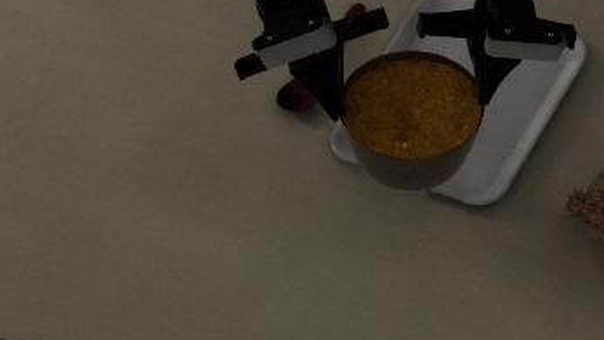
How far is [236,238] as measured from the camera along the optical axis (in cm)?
458.7

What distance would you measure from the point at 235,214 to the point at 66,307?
211mm

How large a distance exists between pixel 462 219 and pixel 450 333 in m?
0.154

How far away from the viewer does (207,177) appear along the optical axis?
4.643 metres

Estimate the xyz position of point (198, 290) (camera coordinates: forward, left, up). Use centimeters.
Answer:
(454.3, 10.7, -12.5)

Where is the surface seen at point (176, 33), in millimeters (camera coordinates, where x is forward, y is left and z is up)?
(4781, 137, 148)

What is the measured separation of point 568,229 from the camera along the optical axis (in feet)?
15.022

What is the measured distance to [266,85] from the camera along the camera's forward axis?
4.726 m

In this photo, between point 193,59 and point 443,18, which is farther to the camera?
point 193,59

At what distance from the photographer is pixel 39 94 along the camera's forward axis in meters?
4.730

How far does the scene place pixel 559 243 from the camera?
456.7 centimetres

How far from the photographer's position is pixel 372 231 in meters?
4.587

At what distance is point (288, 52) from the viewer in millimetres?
4405

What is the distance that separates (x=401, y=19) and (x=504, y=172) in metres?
0.253

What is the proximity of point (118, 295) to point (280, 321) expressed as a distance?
172 millimetres
